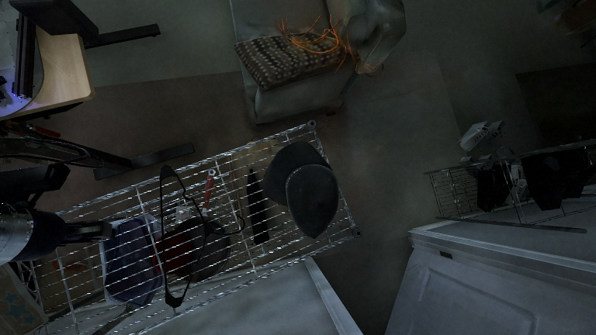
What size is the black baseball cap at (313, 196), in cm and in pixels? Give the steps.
True size ≈ 25.6 cm
Endpoints: (290, 144), (327, 227)
Size in the image = sqrt((327 - 290)^2 + (227 - 144)^2) = 91 px
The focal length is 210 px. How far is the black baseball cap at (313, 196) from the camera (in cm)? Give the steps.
Depth = focal length * true size / size in the image = 210 * 25.6 / 91 = 59.1 cm
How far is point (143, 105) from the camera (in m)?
1.653
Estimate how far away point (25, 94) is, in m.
0.631
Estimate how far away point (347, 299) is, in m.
1.592
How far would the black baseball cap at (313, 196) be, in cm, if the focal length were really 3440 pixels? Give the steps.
Depth = focal length * true size / size in the image = 3440 * 25.6 / 91 = 967.7 cm
